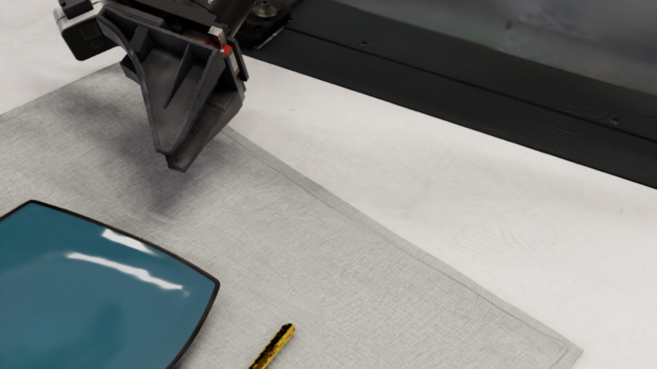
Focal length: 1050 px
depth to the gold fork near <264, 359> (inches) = 26.4
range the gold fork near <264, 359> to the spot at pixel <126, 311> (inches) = 3.9
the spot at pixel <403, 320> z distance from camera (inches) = 28.1
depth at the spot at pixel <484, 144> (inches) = 34.7
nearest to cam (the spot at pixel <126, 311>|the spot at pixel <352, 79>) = spot at pixel <126, 311>
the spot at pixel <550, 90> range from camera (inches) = 37.3
